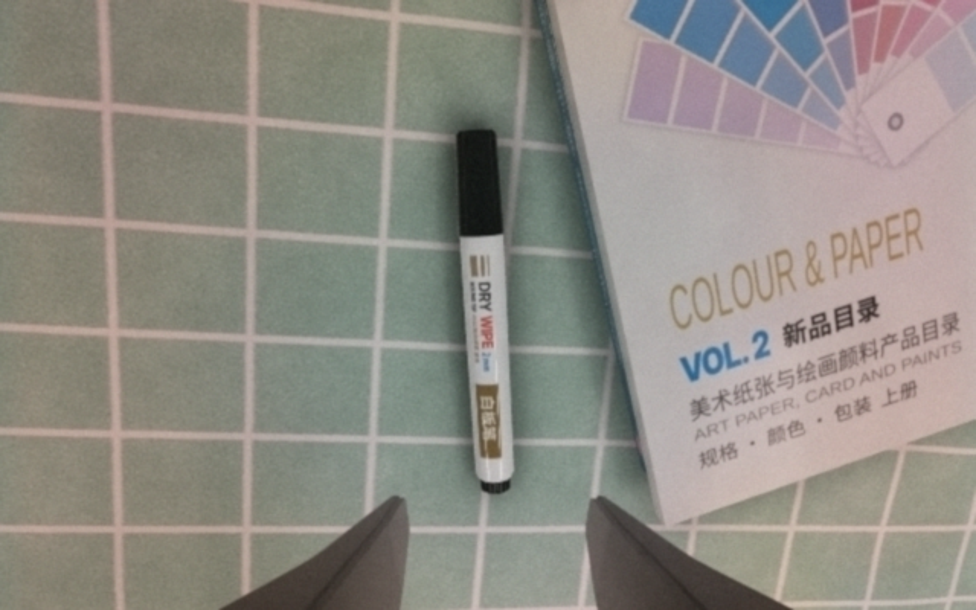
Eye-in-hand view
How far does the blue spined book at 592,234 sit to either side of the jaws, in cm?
It's 3.7 cm to the right.
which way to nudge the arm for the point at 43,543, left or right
Left.
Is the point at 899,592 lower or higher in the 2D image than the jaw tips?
In the 2D image, the point at 899,592 appears lower than the jaw tips.
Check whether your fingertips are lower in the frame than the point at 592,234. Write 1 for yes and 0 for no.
1.
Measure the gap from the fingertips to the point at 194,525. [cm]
That's about 16.6 cm.
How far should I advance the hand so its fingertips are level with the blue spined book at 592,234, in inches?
Approximately 4.8 in.
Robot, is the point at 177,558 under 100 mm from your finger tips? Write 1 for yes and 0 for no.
0
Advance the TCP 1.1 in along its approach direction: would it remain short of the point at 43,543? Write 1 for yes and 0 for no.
1
